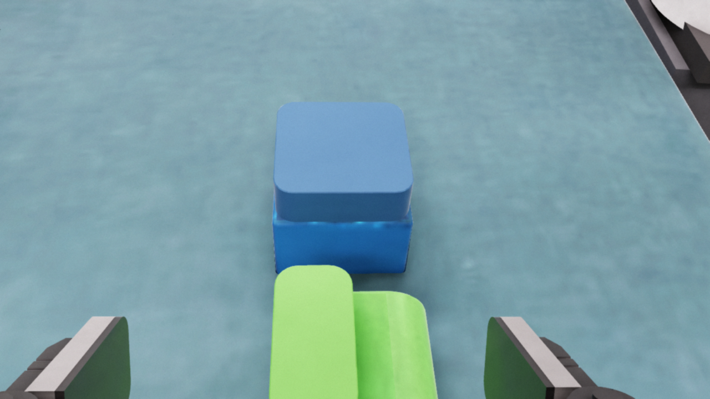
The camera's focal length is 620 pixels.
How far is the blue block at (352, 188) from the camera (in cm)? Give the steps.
True span ≈ 5.9 cm
Edges: (274, 188), (412, 188)
Span in the image = 412 - 274 = 138 px
Depth = focal length × true span / span in the image = 620 × 5.9 / 138 = 26.5 cm
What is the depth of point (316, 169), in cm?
26.9
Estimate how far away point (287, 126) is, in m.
0.287
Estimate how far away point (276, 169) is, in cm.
26.8
